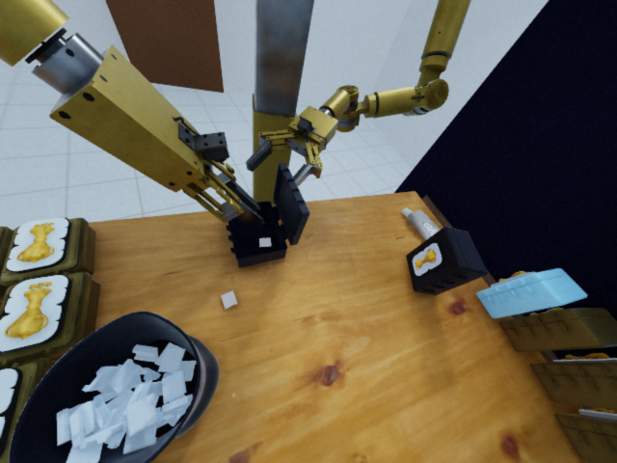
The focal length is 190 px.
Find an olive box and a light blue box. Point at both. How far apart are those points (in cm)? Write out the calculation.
Olive box: at (589, 380), depth ~ 29.8 cm
Light blue box: at (532, 287), depth ~ 34.8 cm
Offset in the image plane ~ 13.4 cm
Depth offset = 34.8 - 29.8 = 5.0 cm
Total distance = sqrt(offset in the image plane**2 + depth offset**2) = sqrt(13.4**2 + 5.0**2) = 14.3 cm
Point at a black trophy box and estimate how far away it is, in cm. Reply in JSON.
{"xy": [286, 201], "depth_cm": 36.1}
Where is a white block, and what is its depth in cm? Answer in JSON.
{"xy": [147, 435], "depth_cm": 15.3}
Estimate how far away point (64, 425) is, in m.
0.14
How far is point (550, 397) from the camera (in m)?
0.34
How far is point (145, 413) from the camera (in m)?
0.15
